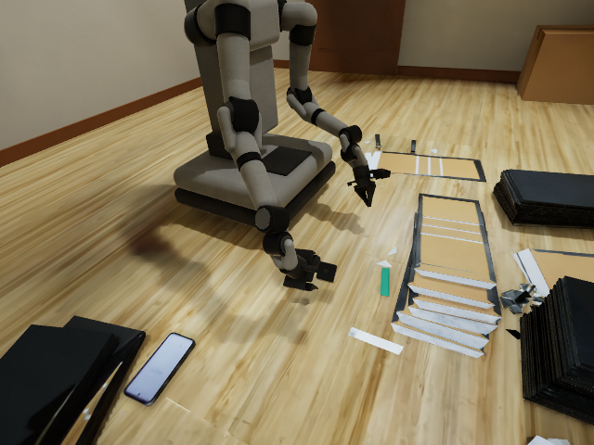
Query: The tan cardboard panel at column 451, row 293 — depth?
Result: ~91.5cm
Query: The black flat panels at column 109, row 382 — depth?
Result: ~72.4cm
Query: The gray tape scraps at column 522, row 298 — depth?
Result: ~90.1cm
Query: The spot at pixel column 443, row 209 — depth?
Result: ~124.6cm
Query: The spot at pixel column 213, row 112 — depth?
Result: ~118.1cm
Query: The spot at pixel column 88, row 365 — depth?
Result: ~70.8cm
